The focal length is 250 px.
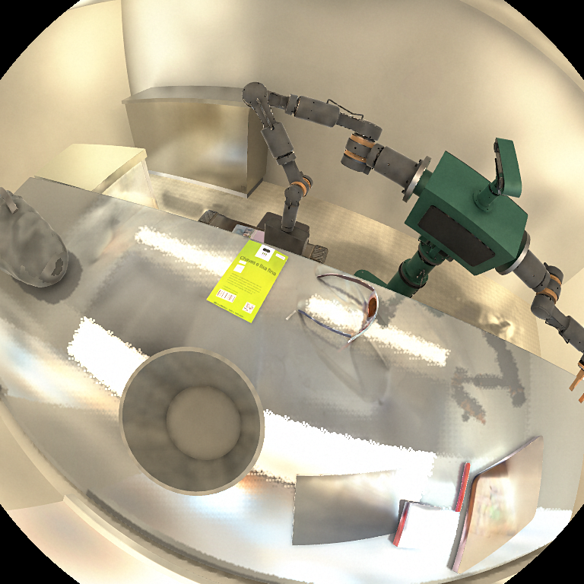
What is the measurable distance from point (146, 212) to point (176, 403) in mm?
546

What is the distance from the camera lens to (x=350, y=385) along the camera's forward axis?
47.1 cm

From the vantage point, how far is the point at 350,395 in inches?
18.17

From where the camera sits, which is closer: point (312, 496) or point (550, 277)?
point (312, 496)

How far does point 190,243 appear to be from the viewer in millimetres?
590

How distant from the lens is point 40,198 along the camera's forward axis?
2.067 feet

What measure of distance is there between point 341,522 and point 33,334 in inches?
33.75

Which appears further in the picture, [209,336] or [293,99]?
[293,99]

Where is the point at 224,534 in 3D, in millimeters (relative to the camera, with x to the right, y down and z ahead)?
(-125, 451, 293)

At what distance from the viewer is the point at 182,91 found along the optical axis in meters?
1.441

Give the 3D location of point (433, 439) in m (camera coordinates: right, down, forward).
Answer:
(0.316, 0.329, 0.422)

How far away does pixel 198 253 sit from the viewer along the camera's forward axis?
578mm

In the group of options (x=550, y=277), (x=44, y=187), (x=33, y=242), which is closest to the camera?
(x=33, y=242)

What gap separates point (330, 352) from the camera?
0.501m

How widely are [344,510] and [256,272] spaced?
1.801 ft

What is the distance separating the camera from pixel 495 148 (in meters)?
0.356

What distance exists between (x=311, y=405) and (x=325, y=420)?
0.134 ft
